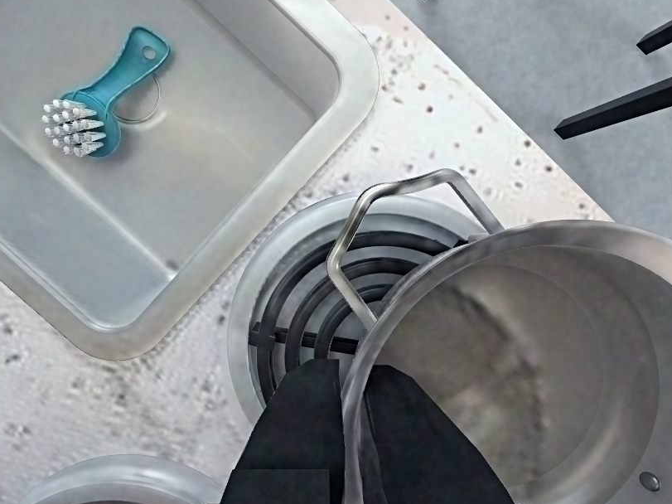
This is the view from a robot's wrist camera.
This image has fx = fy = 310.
- By what amount is the teal brush at (x=80, y=124) deeper than point (x=456, y=73)?
A) 32 mm
B) 17 mm
C) 59 mm
D) 109 mm
- A
- closest to cam between point (x=437, y=96) and point (x=653, y=118)?
A) point (x=437, y=96)
B) point (x=653, y=118)
- A
- How far into the scene is point (x=578, y=349), counting from the camera?
A) 70 mm
B) 101 mm
- B
- How far away does point (x=21, y=410) sit from the point where this was shot?
A) 270 mm
B) 41 mm
C) 144 mm
D) 77 mm
- C
- How far away does point (x=625, y=472) sit from the point where this was shot?
A) 99 mm
B) 62 mm
C) 39 mm
D) 24 mm
- A
- What is the depth value of point (x=645, y=401)?
A) 214 mm
B) 467 mm
C) 98 mm
D) 45 mm
- C
- Give an estimate of the distance between the teal brush at (x=80, y=124) and point (x=21, y=410).
A) 77 mm
B) 146 mm
- B
- Let me check the distance from point (x=456, y=73) to point (x=578, y=349).
A) 115 mm
B) 237 mm
- A
